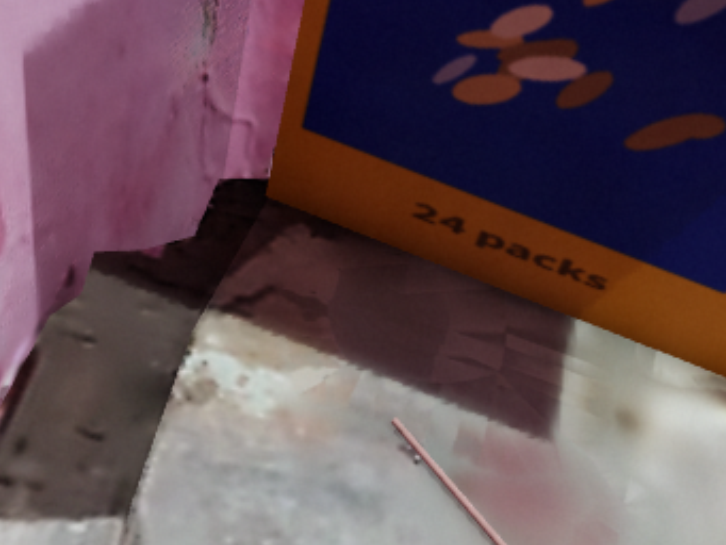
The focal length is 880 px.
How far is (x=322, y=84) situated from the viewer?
0.346 metres

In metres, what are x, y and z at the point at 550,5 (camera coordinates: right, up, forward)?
(0.064, 0.091, 0.300)

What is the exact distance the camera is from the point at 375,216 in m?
0.376

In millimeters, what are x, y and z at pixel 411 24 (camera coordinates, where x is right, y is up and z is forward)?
(18, 90, 320)

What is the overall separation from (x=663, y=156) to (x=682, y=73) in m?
0.033

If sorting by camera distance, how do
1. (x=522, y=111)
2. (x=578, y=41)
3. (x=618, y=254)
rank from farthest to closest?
(x=618, y=254) → (x=522, y=111) → (x=578, y=41)

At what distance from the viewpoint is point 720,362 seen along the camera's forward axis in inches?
14.42

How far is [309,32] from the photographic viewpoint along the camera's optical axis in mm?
335

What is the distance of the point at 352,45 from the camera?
332 millimetres

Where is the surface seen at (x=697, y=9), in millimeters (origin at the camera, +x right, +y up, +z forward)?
(110, 87, 286)

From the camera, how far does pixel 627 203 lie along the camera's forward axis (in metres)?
0.335

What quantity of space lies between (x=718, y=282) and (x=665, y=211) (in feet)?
0.128

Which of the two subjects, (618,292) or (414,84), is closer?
(414,84)

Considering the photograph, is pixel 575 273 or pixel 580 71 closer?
pixel 580 71

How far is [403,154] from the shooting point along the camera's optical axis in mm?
353

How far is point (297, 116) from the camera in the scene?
35.8 centimetres

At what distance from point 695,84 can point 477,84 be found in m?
0.077

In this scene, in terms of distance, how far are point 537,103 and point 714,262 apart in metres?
0.096

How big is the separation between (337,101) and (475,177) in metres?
0.062

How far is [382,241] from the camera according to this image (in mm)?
383

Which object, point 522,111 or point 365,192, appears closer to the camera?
point 522,111

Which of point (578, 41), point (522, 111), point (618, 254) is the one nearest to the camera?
point (578, 41)

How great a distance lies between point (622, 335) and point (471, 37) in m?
0.145
